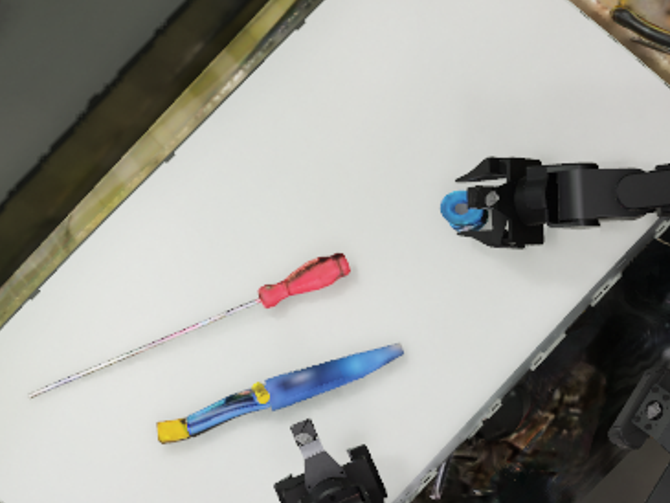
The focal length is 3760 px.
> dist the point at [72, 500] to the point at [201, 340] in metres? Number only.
0.25
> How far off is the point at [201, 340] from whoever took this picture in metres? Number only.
4.52
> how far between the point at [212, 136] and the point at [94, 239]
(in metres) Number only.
0.19
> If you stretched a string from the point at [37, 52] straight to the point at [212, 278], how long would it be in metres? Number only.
0.35
